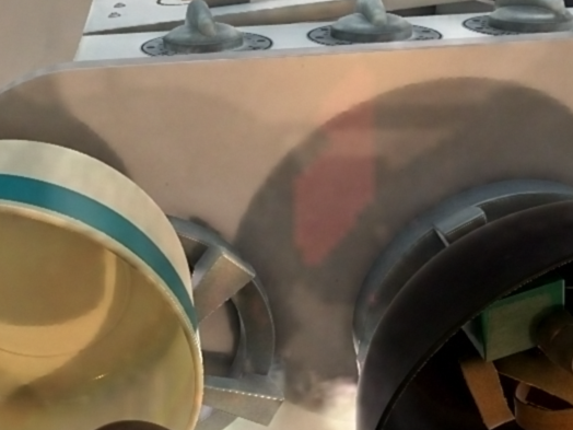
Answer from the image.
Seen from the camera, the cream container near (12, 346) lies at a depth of 0.240 m.
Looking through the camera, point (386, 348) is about 0.221 m away.
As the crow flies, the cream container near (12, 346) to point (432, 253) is 0.179 m.
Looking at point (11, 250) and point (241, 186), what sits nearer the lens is point (11, 250).
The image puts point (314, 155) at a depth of 0.263 m.
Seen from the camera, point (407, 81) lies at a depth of 0.257 m.
